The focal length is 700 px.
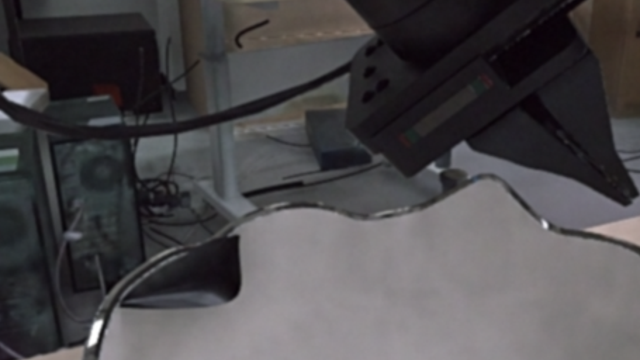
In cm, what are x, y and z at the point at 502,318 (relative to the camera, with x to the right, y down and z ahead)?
(5.2, 3.9, 19.7)

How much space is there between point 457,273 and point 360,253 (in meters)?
0.028

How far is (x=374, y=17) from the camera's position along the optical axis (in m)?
0.214

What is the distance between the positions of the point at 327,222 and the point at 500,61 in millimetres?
84

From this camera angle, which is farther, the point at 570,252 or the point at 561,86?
the point at 561,86

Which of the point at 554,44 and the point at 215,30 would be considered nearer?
the point at 554,44

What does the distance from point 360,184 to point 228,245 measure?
1873mm

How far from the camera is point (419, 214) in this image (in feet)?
0.614

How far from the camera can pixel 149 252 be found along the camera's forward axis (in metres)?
1.695

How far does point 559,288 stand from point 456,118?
0.060 metres

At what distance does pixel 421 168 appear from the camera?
224 mm

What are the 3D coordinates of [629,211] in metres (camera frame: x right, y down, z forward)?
(0.814, 0.084, 1.805)

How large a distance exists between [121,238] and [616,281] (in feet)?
4.678

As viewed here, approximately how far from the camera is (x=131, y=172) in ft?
4.823

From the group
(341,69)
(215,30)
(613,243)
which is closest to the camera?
(613,243)

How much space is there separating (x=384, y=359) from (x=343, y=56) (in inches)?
64.17

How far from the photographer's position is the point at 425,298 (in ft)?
0.661

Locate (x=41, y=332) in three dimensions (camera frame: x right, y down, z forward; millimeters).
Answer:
(-491, 269, 1297)

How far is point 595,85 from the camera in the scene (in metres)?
0.207

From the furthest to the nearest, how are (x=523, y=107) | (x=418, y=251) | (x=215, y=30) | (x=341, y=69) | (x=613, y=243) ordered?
(x=215, y=30) > (x=341, y=69) > (x=523, y=107) > (x=418, y=251) > (x=613, y=243)

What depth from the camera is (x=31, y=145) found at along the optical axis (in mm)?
1324

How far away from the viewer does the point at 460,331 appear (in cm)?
20.2

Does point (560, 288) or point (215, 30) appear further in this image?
point (215, 30)
